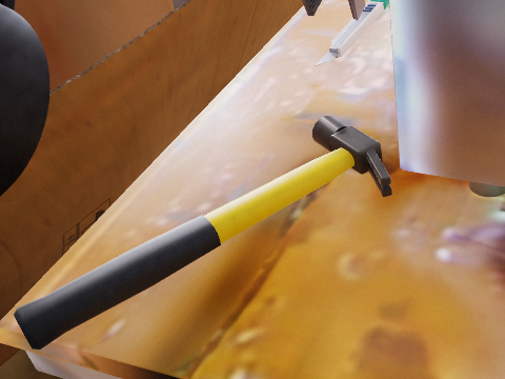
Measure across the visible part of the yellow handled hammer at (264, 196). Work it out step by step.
Actual span ≈ 25.9 cm
Edges: (67, 283), (380, 145)
Span in the image = √((380 − 67)² + (283 − 145)²) = 342 px
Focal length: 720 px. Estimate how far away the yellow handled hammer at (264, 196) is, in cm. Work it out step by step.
Distance from the camera = focal length × actual span ÷ span in the image = 720 × 25.9 ÷ 342 = 54.5 cm
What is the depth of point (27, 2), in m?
1.369
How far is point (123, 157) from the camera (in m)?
1.137
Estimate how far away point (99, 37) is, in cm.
152.6
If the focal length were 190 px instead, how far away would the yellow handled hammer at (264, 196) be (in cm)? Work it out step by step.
Distance from the camera = focal length × actual span ÷ span in the image = 190 × 25.9 ÷ 342 = 14.4 cm
